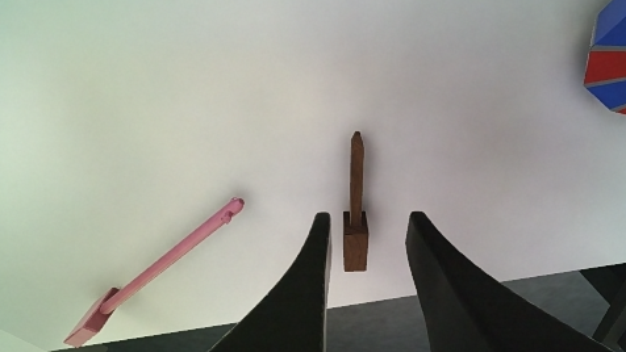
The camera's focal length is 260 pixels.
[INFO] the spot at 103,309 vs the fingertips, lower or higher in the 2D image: Lower.
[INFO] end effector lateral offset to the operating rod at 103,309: Left by 17.9 cm.
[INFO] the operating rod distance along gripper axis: 1.7 cm.
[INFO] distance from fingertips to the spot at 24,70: 16.5 cm.
